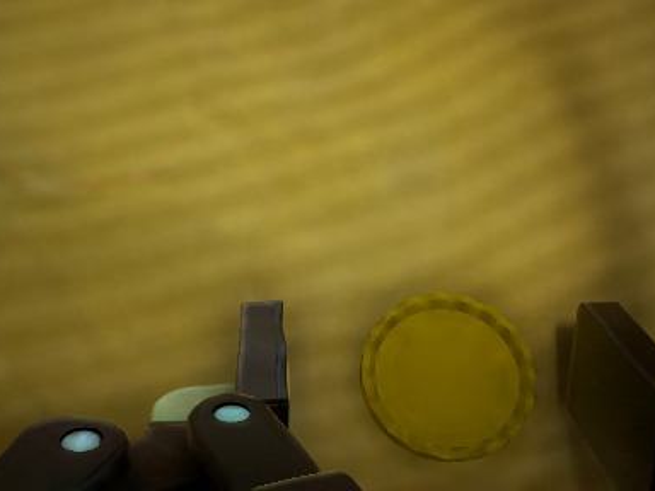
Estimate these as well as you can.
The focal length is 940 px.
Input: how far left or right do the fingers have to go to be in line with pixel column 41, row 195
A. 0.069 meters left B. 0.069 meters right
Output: A. 0.069 meters left
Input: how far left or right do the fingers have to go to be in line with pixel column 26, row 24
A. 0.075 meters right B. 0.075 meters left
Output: B. 0.075 meters left
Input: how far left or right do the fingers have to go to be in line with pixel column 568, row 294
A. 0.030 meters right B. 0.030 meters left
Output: A. 0.030 meters right
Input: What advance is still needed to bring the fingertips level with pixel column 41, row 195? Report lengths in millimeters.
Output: 12 millimeters
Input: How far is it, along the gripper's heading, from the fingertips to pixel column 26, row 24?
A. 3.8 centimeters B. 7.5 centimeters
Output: A. 3.8 centimeters
